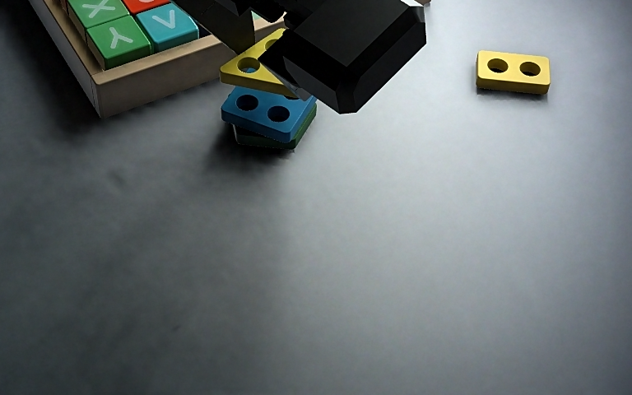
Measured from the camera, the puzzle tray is 25.7in away.
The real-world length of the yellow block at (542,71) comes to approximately 1.8in.
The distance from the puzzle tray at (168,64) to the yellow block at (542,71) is 9.0in.
